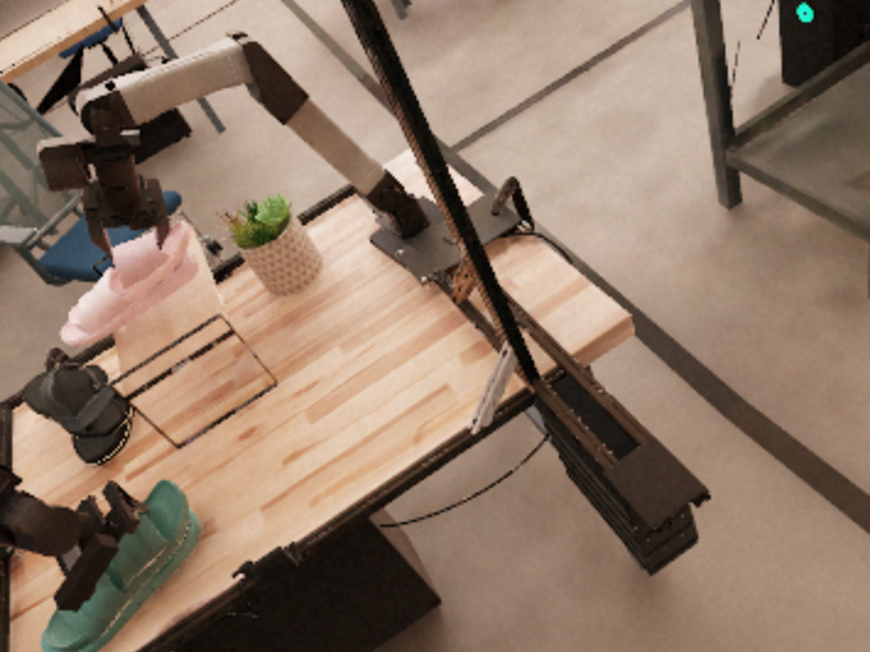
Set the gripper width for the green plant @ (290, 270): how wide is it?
0.12m
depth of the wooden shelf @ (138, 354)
1.21m
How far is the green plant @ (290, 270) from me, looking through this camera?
1.39m
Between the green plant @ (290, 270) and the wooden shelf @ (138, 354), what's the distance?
0.32m
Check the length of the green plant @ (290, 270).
0.18m
